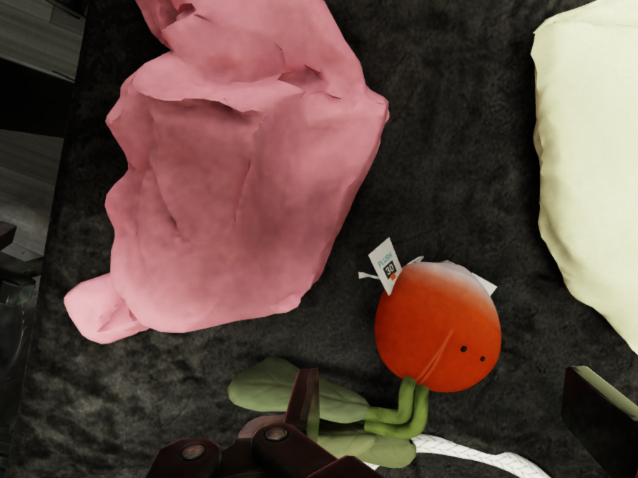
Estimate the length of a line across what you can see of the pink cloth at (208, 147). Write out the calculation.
Actual size ≈ 13.1 cm
Edge pixels: (112, 134), (368, 170)
Size in the image = √((368 − 112)² + (170 − 134)²) = 259 px
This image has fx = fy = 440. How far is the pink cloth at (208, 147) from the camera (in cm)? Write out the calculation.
Distance from the camera = focal length × actual size ÷ size in the image = 440 × 13.1 ÷ 259 = 22.3 cm
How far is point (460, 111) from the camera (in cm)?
27.1
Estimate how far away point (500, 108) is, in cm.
27.1
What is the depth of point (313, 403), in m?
0.13
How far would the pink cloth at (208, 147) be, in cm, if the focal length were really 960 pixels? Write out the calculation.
Distance from the camera = focal length × actual size ÷ size in the image = 960 × 13.1 ÷ 259 = 48.6 cm
